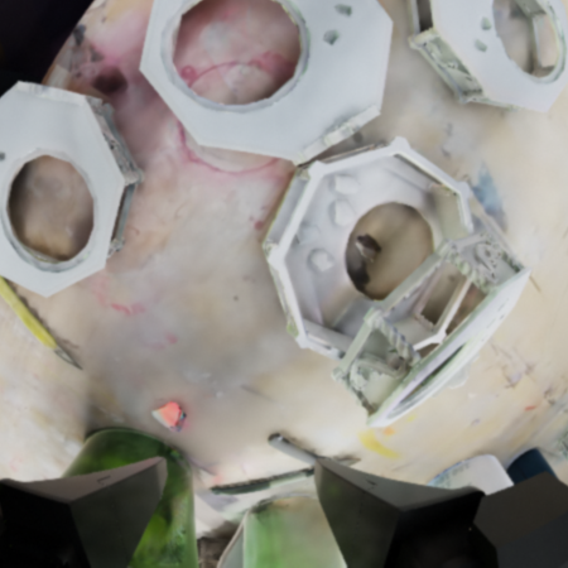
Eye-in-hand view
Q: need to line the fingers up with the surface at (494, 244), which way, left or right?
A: Right
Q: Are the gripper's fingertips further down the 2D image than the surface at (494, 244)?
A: Yes
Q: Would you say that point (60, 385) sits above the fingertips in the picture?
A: Yes
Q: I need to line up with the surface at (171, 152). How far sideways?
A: Left: 4.1 centimetres
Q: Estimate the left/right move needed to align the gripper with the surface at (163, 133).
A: Left: 4.6 centimetres
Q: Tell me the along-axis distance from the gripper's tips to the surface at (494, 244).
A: 1.6 centimetres
